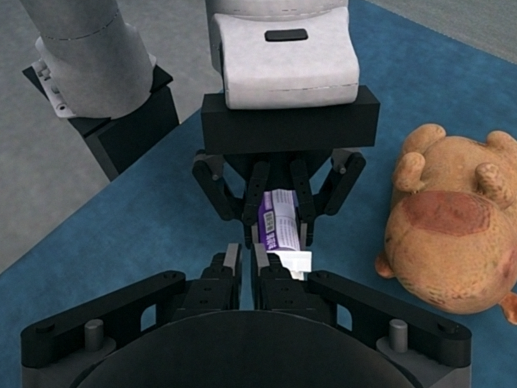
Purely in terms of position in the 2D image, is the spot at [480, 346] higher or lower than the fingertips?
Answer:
lower
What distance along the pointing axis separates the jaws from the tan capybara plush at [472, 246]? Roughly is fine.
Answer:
4 inches
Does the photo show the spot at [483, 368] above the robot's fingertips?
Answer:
no
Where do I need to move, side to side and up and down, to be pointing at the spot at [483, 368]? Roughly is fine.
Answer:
right by 9 inches, down by 7 inches
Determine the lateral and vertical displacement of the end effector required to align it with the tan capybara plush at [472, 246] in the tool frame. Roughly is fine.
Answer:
right by 7 inches, down by 1 inch
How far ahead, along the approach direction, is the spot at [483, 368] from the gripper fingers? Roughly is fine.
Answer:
7 inches
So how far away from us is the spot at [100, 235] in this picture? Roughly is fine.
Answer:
18 inches
